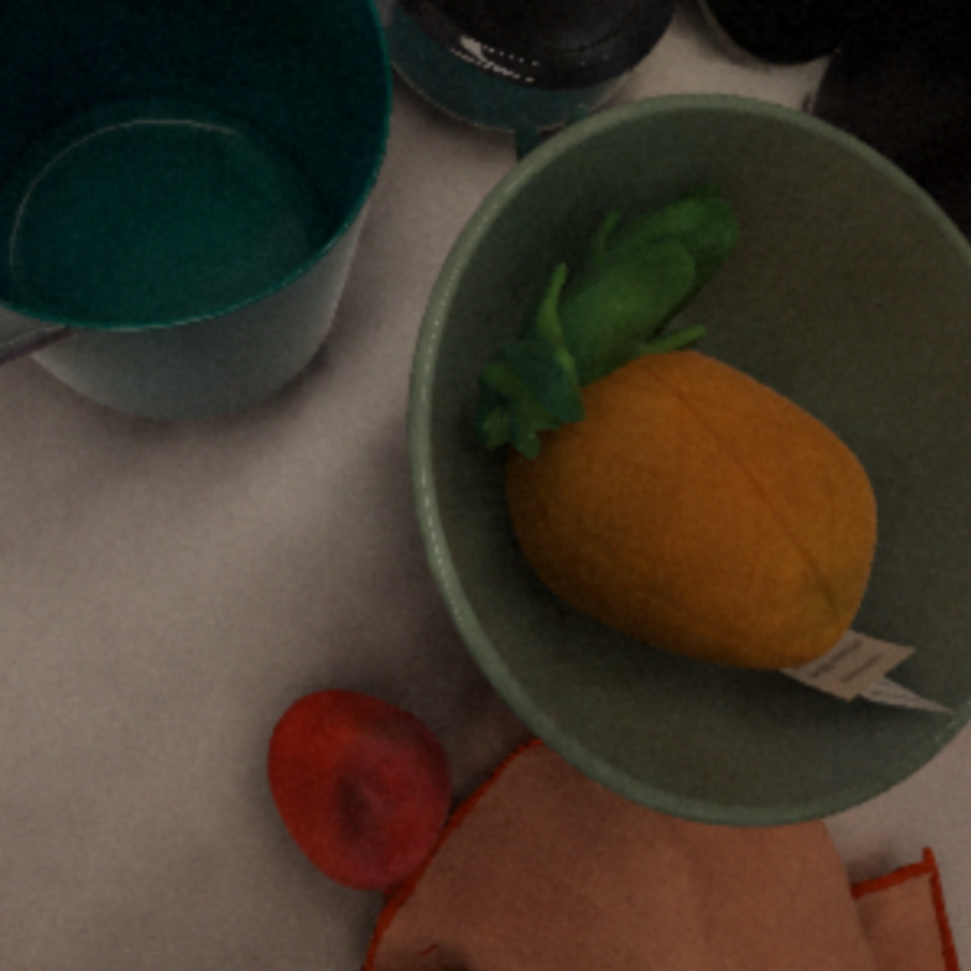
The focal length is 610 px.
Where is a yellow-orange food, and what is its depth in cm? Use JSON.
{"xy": [670, 495], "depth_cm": 14.3}
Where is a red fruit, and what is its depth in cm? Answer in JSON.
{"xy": [355, 810], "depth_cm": 15.3}
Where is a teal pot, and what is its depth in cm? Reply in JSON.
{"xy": [4, 47], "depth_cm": 16.2}
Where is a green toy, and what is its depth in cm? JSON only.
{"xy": [677, 264], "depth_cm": 14.0}
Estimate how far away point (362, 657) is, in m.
0.205
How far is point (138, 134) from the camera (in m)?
0.200
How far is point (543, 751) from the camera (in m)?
0.201
